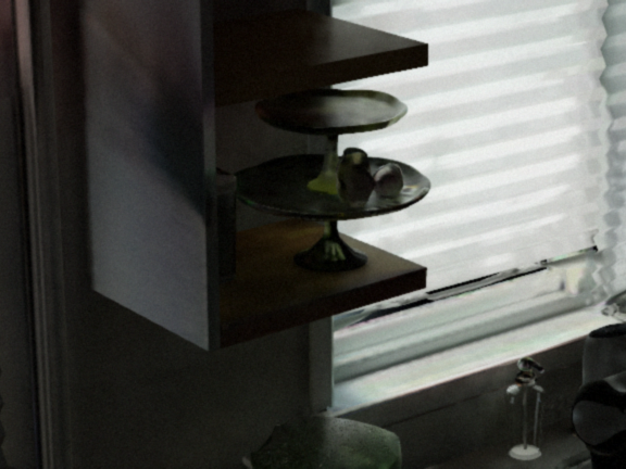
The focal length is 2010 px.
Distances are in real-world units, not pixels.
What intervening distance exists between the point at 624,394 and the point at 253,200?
2.211 ft

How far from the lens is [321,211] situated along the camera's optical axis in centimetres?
294.6

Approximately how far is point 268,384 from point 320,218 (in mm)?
528

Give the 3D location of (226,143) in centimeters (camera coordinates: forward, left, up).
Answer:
(317.2, 13.6, 14.3)

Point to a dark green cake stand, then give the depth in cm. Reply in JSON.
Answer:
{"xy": [286, 187], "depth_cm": 305.8}

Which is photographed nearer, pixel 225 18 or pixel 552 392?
pixel 225 18

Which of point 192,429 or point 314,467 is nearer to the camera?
point 314,467

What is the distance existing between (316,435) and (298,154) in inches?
17.59

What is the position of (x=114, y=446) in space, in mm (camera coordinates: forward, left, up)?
(3189, 315, -337)

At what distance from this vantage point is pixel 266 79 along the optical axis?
2.786 meters

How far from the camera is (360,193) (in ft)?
9.646

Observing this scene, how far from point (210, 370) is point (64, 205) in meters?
0.420

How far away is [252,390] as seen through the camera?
10.942 feet

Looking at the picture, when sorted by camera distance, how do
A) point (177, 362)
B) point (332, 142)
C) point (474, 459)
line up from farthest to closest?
point (474, 459)
point (177, 362)
point (332, 142)

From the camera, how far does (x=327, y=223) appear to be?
3.067m

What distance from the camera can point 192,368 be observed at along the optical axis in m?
3.246

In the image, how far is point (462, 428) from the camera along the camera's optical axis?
3638 mm

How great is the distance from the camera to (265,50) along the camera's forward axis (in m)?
2.917
